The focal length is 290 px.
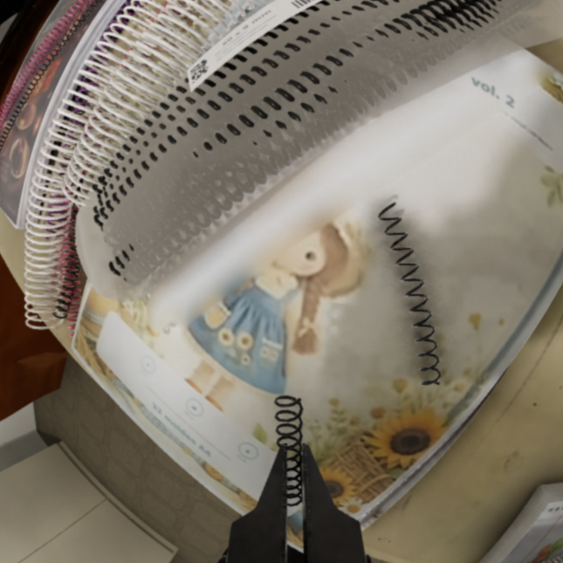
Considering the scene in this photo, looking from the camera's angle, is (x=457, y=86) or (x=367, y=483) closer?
(x=457, y=86)

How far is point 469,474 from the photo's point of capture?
112 millimetres

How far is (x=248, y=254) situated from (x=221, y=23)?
0.394 feet

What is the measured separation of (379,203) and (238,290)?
6.8 cm

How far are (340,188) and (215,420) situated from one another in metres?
0.124

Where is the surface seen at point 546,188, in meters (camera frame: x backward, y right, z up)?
(-0.079, 0.108, 0.040)

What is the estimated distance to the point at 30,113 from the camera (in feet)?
0.579

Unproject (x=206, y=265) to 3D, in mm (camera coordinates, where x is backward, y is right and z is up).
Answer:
(-129, -34, 7)

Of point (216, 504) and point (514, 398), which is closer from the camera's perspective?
point (514, 398)

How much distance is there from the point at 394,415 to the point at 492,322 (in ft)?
0.185

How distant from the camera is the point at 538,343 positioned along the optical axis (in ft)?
0.326

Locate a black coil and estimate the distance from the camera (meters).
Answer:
(281, 425), 0.081 meters

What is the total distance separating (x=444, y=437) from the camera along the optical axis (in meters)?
0.100

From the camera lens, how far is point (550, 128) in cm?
7.4

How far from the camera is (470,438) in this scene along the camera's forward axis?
0.112 meters

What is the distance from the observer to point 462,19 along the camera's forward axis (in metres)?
0.070

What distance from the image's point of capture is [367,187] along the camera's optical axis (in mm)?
105

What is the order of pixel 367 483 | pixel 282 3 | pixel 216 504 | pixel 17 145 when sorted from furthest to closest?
pixel 216 504 > pixel 17 145 > pixel 367 483 > pixel 282 3
